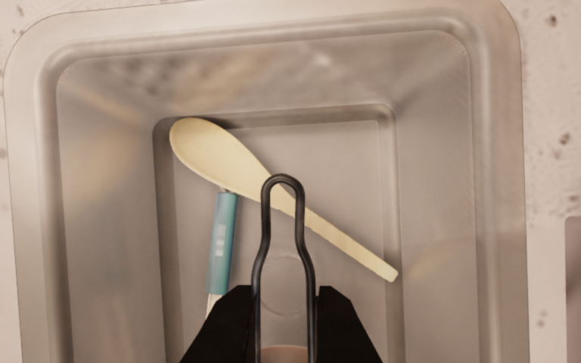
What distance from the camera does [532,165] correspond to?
9.1 cm

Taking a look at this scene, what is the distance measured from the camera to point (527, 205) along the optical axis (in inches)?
3.62

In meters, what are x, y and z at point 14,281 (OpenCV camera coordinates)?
(-0.109, 0.039, 0.104)

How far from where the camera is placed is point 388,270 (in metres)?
0.152

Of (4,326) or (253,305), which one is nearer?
(253,305)

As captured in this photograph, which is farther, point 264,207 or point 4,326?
point 4,326

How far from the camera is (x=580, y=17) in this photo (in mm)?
89

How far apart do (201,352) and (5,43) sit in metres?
0.135

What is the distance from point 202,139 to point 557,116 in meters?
0.160

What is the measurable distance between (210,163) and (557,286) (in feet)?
0.535

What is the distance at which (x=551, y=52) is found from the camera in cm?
9.0

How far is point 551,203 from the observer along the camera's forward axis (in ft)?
0.300

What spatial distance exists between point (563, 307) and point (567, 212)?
3.3 cm

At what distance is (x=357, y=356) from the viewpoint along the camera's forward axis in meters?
0.064

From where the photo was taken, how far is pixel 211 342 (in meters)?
0.068

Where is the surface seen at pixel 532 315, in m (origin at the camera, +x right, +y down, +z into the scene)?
(0.085, 0.047, 0.093)
